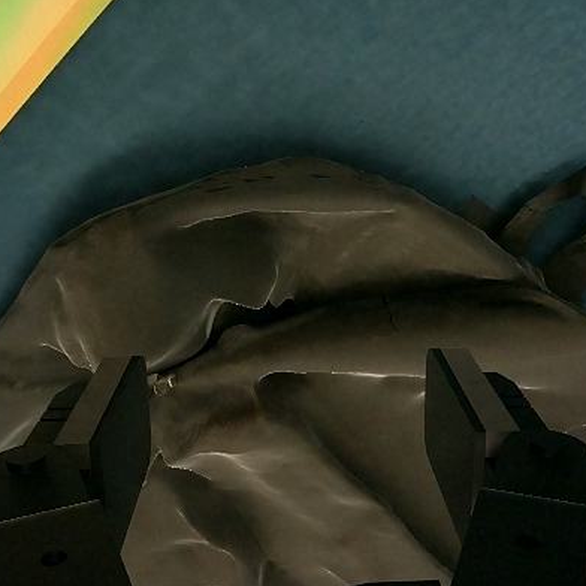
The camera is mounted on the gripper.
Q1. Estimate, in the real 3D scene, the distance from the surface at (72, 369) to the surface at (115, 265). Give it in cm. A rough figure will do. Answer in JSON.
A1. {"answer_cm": 10}

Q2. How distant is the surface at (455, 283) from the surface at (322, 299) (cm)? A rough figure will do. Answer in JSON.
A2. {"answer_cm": 6}

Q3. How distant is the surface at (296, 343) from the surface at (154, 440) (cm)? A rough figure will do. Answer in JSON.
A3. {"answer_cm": 9}

